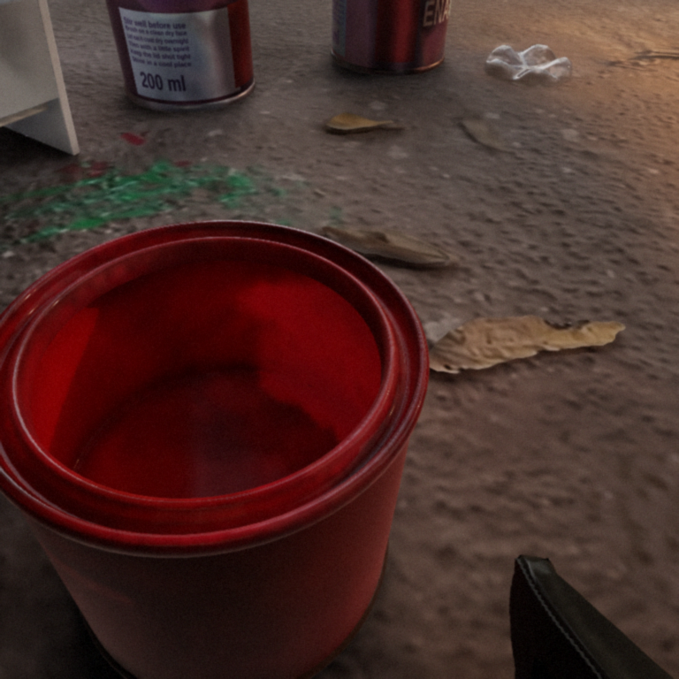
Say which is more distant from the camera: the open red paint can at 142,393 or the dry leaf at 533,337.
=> dry leaf
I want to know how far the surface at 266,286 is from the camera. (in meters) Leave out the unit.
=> 0.143
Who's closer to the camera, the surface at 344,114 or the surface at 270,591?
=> surface at 270,591
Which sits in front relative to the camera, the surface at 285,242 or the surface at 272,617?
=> surface at 272,617
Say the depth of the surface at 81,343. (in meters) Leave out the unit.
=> 0.129
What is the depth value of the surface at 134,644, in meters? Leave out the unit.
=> 0.105
